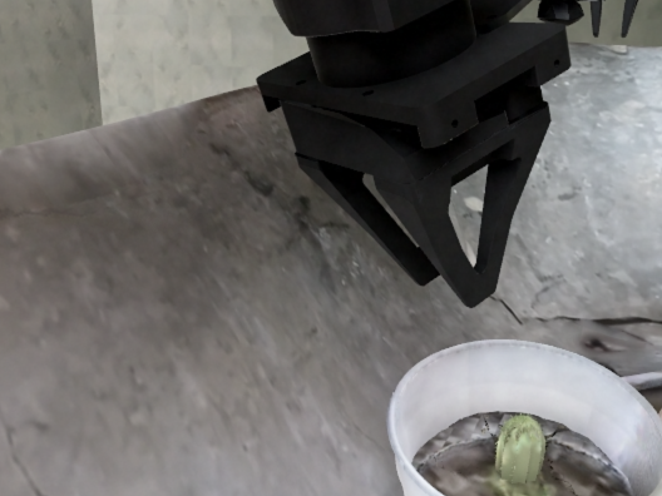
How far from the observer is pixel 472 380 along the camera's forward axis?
353 mm

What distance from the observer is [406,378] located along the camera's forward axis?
12.87 inches

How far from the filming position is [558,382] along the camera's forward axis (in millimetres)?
346

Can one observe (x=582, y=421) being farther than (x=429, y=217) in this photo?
Yes

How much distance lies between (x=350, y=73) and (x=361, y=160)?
0.096ft

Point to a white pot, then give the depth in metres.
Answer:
(556, 398), 0.348 metres

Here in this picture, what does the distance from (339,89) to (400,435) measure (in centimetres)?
15.1

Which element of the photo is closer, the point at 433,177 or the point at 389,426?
the point at 433,177

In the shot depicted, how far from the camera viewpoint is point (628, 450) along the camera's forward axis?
320 mm

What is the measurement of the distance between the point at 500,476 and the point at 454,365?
5.2cm

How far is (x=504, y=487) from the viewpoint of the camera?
12.51 inches

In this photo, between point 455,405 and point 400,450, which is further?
point 455,405

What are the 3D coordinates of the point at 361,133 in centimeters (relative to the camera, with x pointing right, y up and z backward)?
(1.0, 3.8, -25.6)

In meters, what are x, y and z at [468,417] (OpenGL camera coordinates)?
(0.064, -0.079, -0.356)

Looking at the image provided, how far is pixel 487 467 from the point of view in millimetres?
328

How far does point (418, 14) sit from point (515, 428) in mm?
176

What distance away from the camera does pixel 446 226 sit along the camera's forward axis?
0.867 ft

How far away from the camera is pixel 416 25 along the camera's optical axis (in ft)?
0.78
